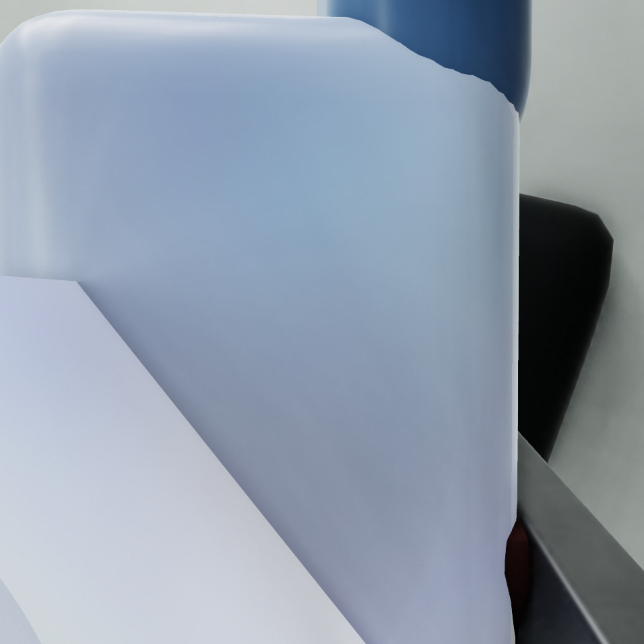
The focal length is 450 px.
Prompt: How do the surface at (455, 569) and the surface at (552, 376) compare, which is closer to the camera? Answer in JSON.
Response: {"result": "surface at (455, 569)"}

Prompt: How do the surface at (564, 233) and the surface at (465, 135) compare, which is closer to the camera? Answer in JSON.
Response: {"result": "surface at (465, 135)"}

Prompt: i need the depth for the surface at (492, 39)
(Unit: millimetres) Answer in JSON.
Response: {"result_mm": 33}

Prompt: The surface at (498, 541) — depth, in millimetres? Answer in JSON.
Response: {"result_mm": 35}

